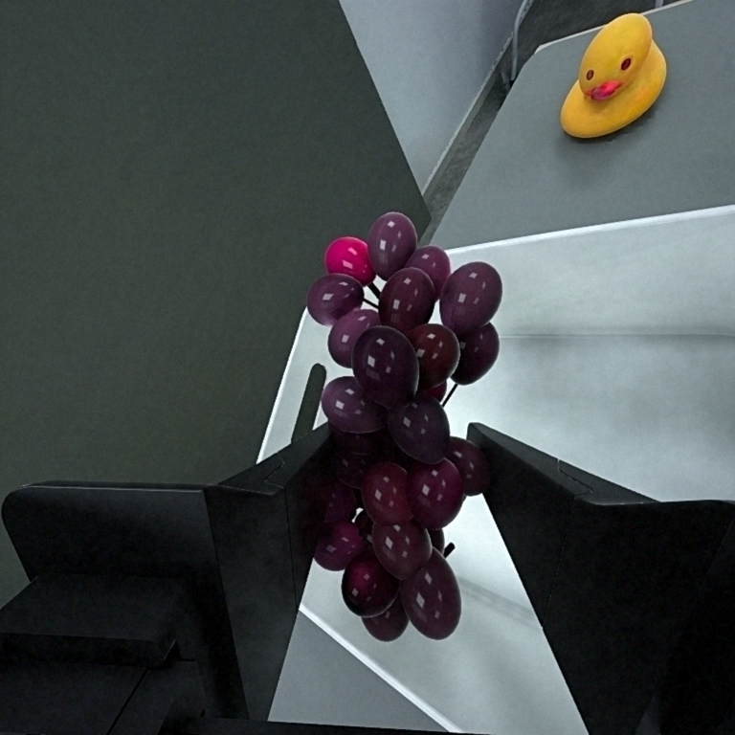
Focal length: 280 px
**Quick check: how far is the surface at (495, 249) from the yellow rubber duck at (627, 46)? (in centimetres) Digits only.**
18.0

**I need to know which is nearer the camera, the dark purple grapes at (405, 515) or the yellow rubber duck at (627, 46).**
dark purple grapes

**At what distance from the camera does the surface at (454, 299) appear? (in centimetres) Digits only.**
8.0

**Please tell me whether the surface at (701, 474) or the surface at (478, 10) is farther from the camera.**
surface at (478, 10)

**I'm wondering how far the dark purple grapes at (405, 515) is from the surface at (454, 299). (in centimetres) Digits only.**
6.6

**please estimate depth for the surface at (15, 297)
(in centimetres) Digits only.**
53.4

